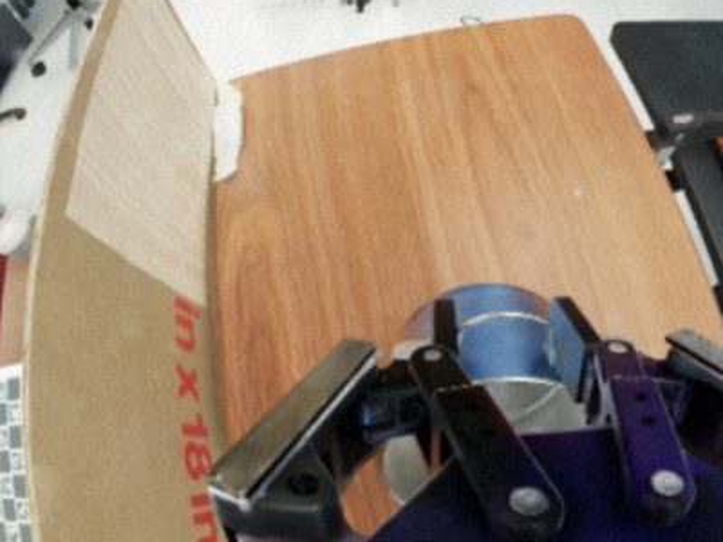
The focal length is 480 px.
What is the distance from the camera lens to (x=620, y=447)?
0.265 feet

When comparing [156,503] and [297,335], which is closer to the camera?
[156,503]

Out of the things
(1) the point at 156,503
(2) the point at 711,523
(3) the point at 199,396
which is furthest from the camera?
(3) the point at 199,396

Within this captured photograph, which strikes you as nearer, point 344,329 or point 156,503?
point 156,503

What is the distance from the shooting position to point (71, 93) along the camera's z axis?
205mm

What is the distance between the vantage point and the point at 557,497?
68 mm

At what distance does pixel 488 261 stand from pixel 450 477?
23.8 centimetres

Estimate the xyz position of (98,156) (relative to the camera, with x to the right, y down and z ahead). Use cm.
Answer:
(-14.3, -5.9, 22.9)

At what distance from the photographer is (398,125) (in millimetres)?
359

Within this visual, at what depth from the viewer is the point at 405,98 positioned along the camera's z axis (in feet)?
1.21

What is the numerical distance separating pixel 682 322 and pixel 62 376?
348 mm

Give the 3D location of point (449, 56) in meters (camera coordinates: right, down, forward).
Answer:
(0.070, -0.181, 0.376)

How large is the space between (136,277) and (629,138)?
0.35 metres

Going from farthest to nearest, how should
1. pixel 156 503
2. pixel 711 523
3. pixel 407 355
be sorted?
pixel 156 503 → pixel 407 355 → pixel 711 523

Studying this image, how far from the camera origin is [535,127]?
1.104ft

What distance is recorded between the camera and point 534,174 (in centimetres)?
32.3

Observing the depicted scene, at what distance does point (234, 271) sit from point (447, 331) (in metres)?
0.23

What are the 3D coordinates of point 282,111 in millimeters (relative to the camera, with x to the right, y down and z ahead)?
(-68, -132, 387)

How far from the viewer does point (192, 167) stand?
35.2 centimetres

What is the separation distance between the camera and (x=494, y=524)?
0.07m

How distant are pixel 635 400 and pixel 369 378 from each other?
0.203 ft

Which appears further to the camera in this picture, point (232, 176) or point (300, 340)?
point (232, 176)

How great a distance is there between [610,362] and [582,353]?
0.02 m
